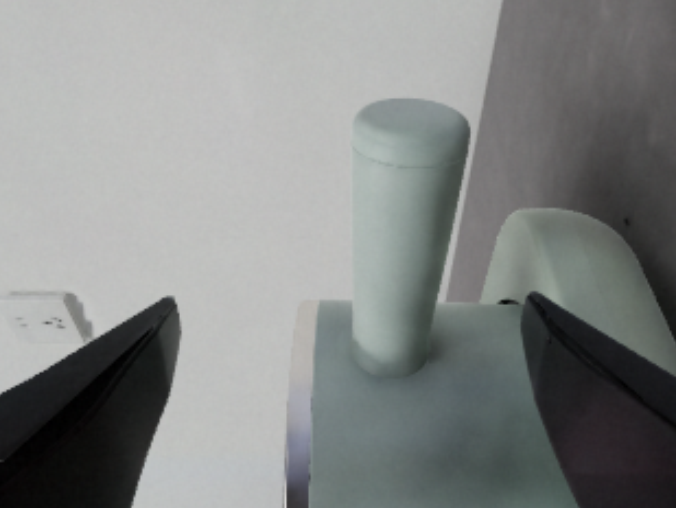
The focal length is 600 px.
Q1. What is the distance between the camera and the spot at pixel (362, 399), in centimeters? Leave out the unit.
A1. 18.9

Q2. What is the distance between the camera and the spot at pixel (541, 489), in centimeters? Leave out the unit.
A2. 17.5

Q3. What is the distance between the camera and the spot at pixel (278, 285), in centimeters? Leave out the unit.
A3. 71.0

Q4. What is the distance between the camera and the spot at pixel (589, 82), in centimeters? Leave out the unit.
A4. 30.9

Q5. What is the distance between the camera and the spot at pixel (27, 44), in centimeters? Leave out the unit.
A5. 51.8

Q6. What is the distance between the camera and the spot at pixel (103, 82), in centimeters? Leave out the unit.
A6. 53.9

